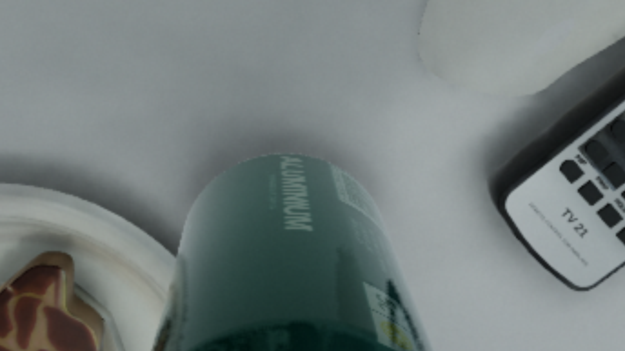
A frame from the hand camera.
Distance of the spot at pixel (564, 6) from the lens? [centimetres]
22.0 cm
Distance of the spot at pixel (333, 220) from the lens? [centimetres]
16.6 cm
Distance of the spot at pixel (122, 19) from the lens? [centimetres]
21.4 cm
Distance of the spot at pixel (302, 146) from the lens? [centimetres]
23.3 cm
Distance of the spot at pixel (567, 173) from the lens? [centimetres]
21.6 cm
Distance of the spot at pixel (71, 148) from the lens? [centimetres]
22.9 cm
